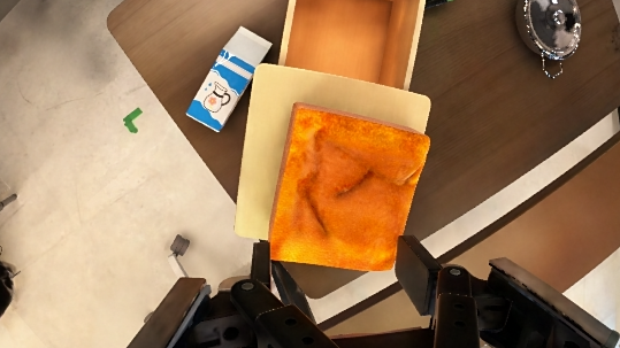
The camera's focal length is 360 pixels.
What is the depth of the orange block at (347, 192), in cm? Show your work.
True span ≈ 11.1 cm
Edges: (332, 266), (363, 116)
Apparent span = sqrt((363 - 332)^2 + (266 - 116)^2) = 153 px
Depth = focal length * true span / apparent span = 360 * 11.1 / 153 = 26.1 cm
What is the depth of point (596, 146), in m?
1.105
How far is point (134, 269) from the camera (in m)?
1.266
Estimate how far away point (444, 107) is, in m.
0.385
